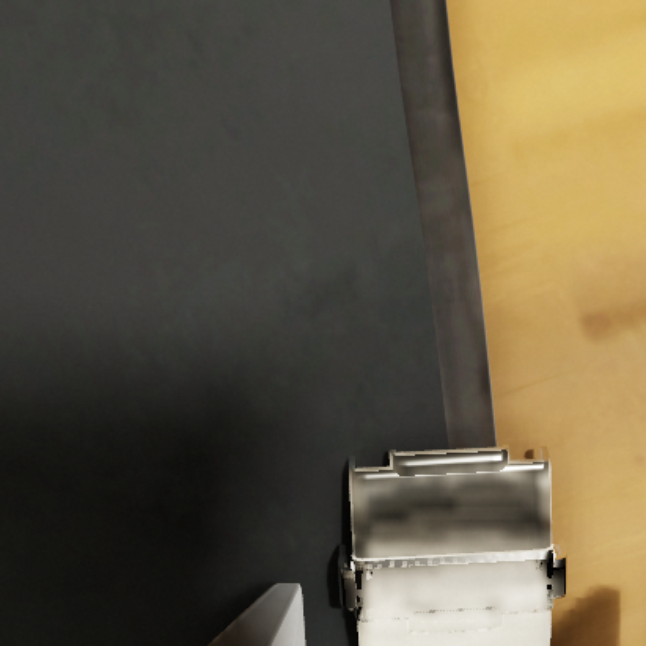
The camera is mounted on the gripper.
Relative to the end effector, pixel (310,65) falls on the left.
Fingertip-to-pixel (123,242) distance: 5.7 centimeters.
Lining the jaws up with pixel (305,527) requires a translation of 2.0 centimeters left and 0.8 centimeters up.
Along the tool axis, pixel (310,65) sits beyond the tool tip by 0.7 centimeters.
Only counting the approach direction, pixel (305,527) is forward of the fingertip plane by 0.7 centimeters.
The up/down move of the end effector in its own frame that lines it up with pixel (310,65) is 6.1 centimeters up.
